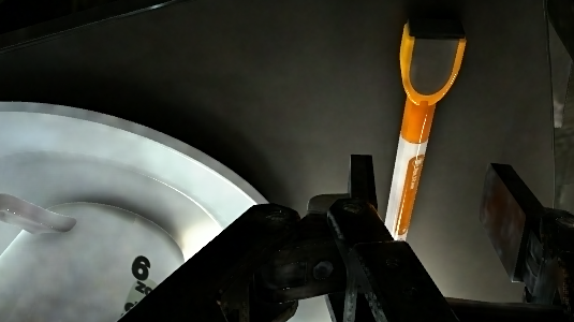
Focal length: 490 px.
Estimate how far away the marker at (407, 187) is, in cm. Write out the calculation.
Actual size: about 1.0 cm
Edges: (391, 184), (417, 189)
Size in pixels = sqrt((417 - 391)^2 + (189 - 184)^2) = 26 px
Distance from the camera = focal length * actual size / size in pixels = 490 * 1.0 / 26 = 18.8 cm
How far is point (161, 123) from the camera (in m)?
0.19
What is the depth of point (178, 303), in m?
0.09
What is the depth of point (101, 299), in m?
0.18
